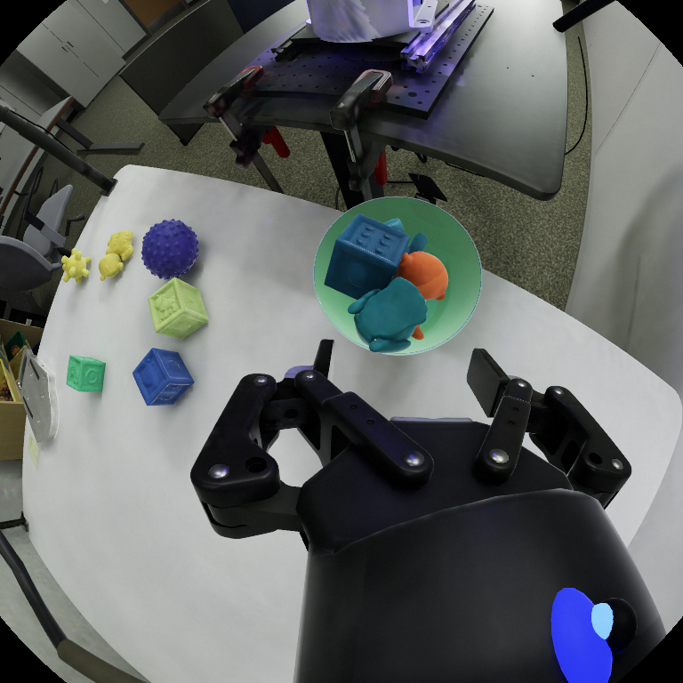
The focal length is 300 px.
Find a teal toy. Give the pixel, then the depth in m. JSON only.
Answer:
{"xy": [394, 309], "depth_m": 0.224}

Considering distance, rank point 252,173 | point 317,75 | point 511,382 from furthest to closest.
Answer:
point 252,173, point 317,75, point 511,382

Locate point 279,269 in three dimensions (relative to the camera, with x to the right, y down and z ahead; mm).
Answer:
(-78, -91, 367)

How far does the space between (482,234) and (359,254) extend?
0.92 m

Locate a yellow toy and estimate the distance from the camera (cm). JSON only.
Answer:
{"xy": [108, 269], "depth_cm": 40.7}

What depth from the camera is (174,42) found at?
82.0cm

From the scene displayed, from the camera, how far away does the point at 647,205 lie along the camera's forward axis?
1.427 ft

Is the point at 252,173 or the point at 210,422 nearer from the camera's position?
the point at 210,422

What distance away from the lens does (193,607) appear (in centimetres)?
32.3

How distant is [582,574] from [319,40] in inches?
19.35

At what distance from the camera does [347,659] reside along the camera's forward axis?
0.02m

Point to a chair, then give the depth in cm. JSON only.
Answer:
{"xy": [29, 257], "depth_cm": 81.8}

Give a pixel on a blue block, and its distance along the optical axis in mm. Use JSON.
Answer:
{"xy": [367, 267], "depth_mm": 243}

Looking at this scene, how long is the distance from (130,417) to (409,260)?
46.0 centimetres

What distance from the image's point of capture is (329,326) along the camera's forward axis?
0.34 m

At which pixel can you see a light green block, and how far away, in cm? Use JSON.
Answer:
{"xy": [177, 309], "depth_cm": 33.1}

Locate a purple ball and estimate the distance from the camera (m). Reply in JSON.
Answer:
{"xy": [171, 248], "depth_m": 0.330}

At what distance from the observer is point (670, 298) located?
1.070ft

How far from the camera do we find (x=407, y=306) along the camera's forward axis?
221 millimetres

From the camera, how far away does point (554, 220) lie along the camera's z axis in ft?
2.93

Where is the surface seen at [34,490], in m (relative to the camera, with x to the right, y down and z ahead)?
(-0.861, 0.417, 0.451)

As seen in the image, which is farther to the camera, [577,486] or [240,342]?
[240,342]

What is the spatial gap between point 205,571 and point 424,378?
0.42 meters
